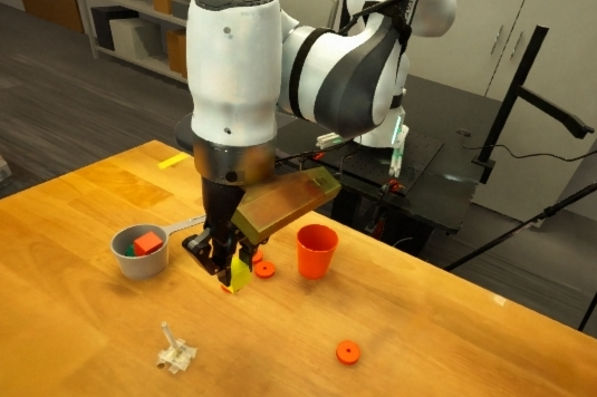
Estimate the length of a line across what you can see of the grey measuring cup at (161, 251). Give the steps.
Real span: about 8.0 cm
Edges: (157, 225), (164, 269)
Span in pixels = sqrt((164 - 157)^2 + (269 - 225)^2) = 45 px
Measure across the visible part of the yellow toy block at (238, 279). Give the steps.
Real span: about 4.3 cm
Edges: (235, 291), (243, 262)
Span in pixels = sqrt((243 - 235)^2 + (291 - 262)^2) = 30 px
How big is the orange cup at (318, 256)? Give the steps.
Real span: about 10.4 cm
Edges: (318, 224), (318, 279)
Span in pixels = 279 - 224 = 55 px
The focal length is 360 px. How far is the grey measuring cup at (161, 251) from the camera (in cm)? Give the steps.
Depth = focal length * real span / span in pixels = 360 * 8.0 / 45 = 64.0 cm
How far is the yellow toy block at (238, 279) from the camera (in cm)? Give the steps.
Depth = focal length * real span / span in pixels = 360 * 4.3 / 30 = 51.6 cm
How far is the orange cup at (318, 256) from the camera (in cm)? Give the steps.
Depth = focal length * real span / span in pixels = 360 * 10.4 / 55 = 68.1 cm
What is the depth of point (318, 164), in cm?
96.4
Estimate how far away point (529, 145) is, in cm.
200.2
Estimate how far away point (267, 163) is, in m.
0.386
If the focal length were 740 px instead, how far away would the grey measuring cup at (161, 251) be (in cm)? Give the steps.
Depth = focal length * real span / span in pixels = 740 * 8.0 / 45 = 131.6 cm
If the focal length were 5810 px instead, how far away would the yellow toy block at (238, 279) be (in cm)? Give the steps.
Depth = focal length * real span / span in pixels = 5810 * 4.3 / 30 = 832.8 cm
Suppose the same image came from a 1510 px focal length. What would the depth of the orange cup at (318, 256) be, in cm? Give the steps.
Depth = focal length * real span / span in pixels = 1510 * 10.4 / 55 = 285.5 cm
